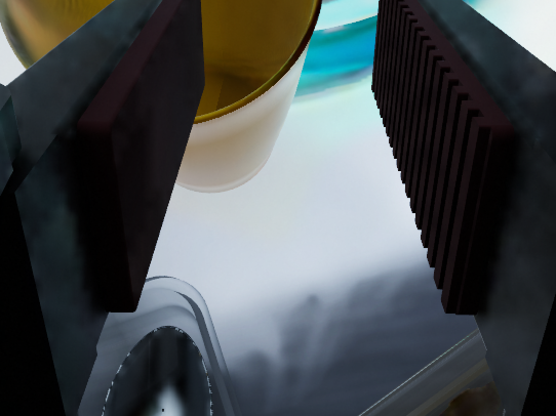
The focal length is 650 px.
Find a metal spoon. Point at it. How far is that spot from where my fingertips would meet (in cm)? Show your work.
Where the fingertips would meet: pixel (289, 34), depth ~ 12.0 cm
Metal spoon: pixel (166, 381), depth ~ 24.5 cm
Ahead = object depth - fingertip depth = 24.5 - 12.0 = 12.5 cm
Right of the fingertips ~ -4.5 cm
Down from the fingertips ~ 9.6 cm
Straight-line distance = sqrt(ahead**2 + right**2 + down**2) = sqrt(12.5**2 + (-4.5)**2 + 9.6**2) = 16.4 cm
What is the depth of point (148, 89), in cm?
7.2
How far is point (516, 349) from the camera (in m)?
0.056
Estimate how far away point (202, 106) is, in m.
0.263
